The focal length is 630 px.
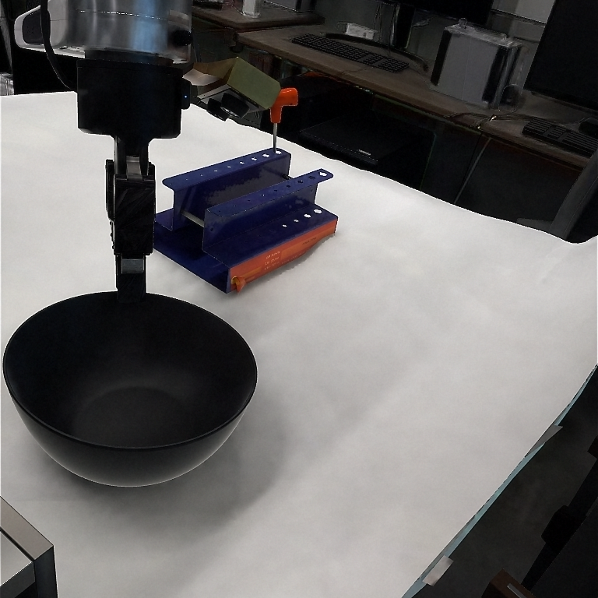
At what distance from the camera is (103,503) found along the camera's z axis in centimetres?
42.5

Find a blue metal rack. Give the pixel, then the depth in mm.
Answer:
(229, 223), 660 mm

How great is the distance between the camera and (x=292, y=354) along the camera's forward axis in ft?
1.921

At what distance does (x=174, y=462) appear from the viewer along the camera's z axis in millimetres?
397

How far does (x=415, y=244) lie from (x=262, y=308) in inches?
10.10

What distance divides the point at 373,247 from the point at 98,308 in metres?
0.363

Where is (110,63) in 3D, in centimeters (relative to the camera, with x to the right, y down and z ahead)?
(-12.8, -15.9, 42.9)

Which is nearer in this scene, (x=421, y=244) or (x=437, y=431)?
(x=437, y=431)

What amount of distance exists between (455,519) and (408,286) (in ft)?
1.024

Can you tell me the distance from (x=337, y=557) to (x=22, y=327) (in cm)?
26.3

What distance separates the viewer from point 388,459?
1.606 feet

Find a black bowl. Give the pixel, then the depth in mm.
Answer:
[75,392], 488 mm

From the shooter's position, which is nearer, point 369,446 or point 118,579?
point 118,579

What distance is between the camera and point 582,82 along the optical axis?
75.74 inches

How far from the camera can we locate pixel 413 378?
58.6 centimetres

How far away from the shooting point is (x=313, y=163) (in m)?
0.924

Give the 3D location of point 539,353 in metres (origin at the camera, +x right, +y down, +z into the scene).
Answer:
(0.233, 0.052, 0.614)

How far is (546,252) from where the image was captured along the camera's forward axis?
2.404 feet

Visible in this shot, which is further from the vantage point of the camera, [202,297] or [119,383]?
[202,297]
